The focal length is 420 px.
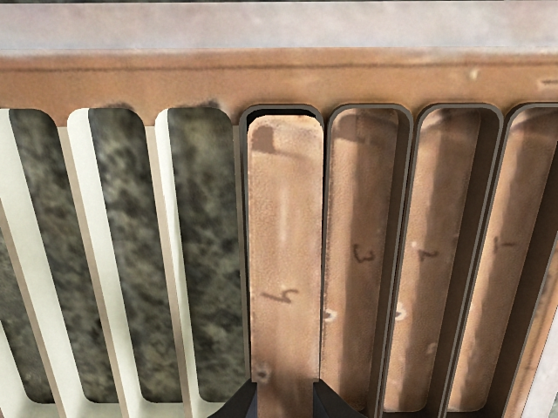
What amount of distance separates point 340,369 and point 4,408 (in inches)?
5.15

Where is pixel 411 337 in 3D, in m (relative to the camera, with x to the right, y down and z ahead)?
(0.050, 0.048, 0.158)

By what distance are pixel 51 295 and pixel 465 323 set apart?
14.5 centimetres

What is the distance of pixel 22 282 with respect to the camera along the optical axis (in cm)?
13.7

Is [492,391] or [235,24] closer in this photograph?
[235,24]

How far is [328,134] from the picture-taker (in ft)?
0.38

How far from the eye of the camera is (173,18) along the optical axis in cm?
10.5

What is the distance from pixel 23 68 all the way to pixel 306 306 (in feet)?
0.33

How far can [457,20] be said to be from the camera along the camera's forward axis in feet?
0.35

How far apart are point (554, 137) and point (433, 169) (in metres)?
0.04

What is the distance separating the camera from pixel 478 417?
17.2 centimetres

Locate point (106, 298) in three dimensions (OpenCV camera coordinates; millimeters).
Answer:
(-58, 30, 143)

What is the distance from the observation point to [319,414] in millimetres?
114

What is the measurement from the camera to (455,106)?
0.11m

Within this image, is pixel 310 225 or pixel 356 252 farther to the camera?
pixel 356 252

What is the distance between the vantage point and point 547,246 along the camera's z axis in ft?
0.43

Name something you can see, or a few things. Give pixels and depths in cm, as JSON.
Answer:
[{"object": "brown wooden slat", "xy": [276, 265], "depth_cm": 12.2}]

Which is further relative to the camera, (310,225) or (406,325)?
(406,325)
